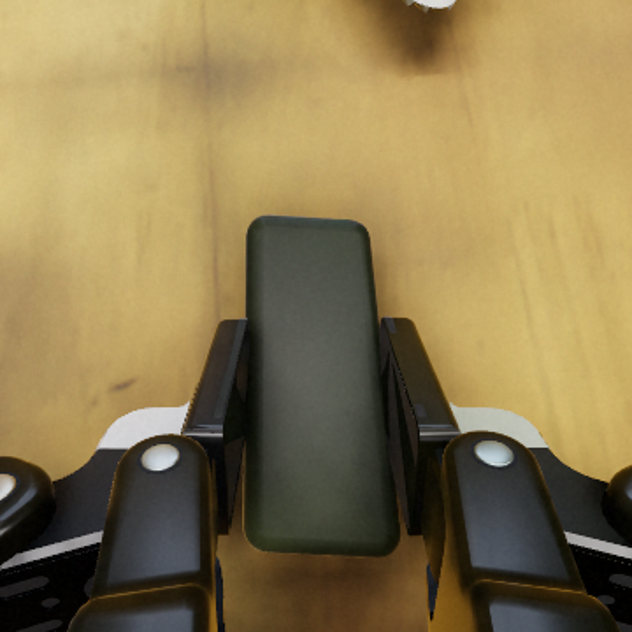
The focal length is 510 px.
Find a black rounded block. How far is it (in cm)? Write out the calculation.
Location: (327, 285)
Opposite edges: (321, 217), (321, 554)
Apparent span = 554 − 217 = 337 px
Real span ≈ 6.9 cm
Depth = focal length × real span / apparent span = 510 × 6.9 / 337 = 10.4 cm
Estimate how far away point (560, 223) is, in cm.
13.4
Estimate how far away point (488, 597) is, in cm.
4.4
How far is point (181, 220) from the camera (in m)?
0.14
